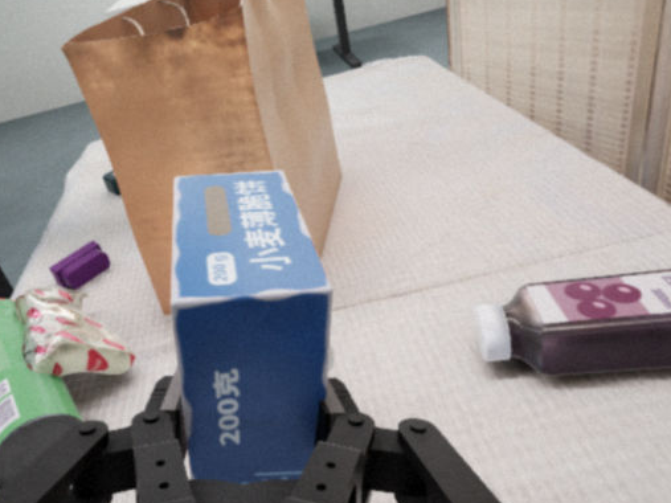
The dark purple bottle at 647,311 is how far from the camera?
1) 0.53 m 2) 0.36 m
2)
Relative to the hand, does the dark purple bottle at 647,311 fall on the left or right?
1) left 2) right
2)
